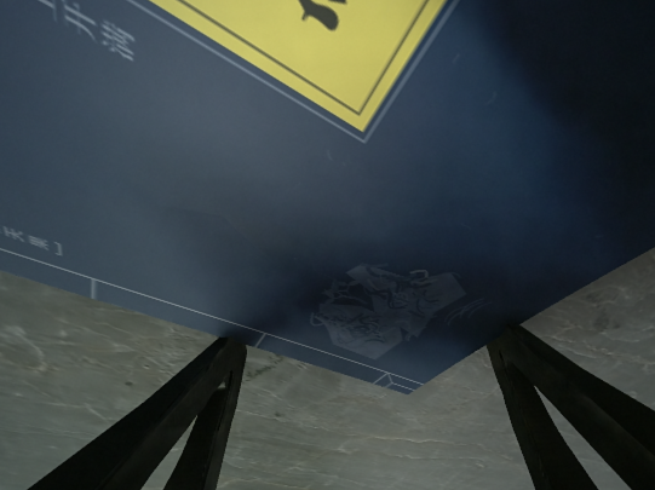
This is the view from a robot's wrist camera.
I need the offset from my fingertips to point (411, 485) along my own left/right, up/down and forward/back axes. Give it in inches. right by 1.3 inches, down by 6.7 inches, forward by 0.2 inches
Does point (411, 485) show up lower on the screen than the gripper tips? yes
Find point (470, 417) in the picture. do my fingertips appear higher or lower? higher
